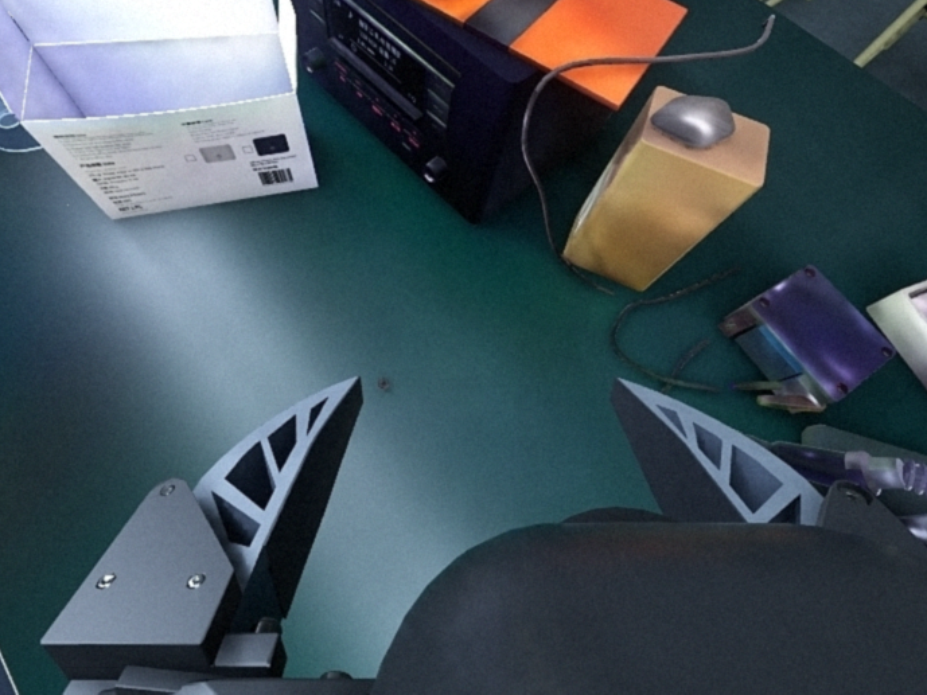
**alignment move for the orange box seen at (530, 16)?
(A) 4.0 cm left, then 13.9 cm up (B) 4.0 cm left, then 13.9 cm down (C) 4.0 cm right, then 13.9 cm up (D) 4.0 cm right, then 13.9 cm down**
(C)

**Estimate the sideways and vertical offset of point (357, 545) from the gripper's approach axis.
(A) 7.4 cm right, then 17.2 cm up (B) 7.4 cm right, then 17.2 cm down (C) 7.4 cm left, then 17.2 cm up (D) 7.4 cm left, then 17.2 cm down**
(D)

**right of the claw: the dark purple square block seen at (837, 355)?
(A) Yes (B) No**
(A)

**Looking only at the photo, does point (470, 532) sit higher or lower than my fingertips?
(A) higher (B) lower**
(B)

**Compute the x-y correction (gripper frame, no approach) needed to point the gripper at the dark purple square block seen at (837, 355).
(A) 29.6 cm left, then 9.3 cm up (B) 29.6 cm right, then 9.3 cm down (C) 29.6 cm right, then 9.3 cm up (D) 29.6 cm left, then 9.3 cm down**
(B)

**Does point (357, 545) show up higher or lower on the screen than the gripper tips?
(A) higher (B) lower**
(B)

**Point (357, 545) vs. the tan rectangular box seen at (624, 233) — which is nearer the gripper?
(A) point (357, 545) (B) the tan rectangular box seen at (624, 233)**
(A)

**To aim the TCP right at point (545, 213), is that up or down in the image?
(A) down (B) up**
(B)

